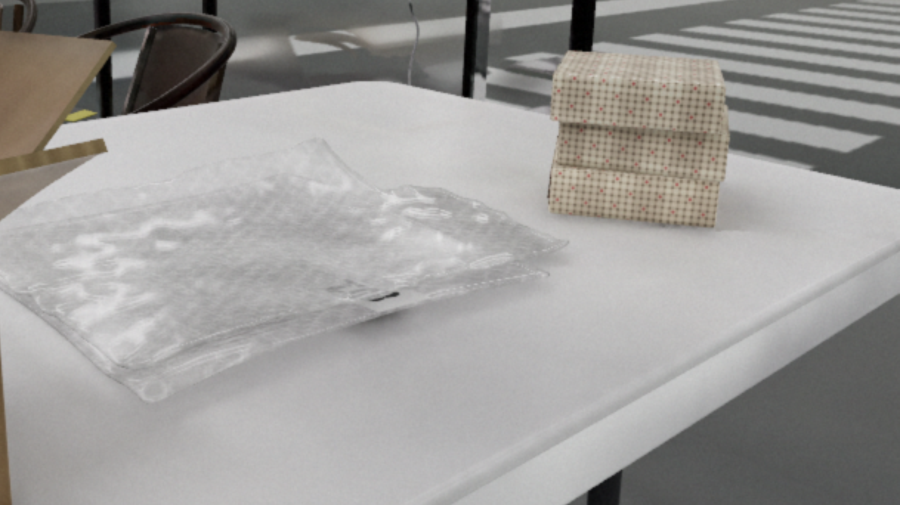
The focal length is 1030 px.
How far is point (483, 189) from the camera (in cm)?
72.6
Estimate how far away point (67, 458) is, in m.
0.376
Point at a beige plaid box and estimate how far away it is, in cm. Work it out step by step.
Position in the image: (619, 78)
Endpoints: (552, 83), (725, 98)
Size in pixels = sqrt((725 - 552)^2 + (98 - 83)^2) = 174 px
Physical size: about 10.3 cm
Depth = focal length * physical size / size in pixels = 1030 * 10.3 / 174 = 61.0 cm
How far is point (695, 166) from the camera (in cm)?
64.3
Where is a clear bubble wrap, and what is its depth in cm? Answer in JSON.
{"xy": [305, 238], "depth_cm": 58.8}
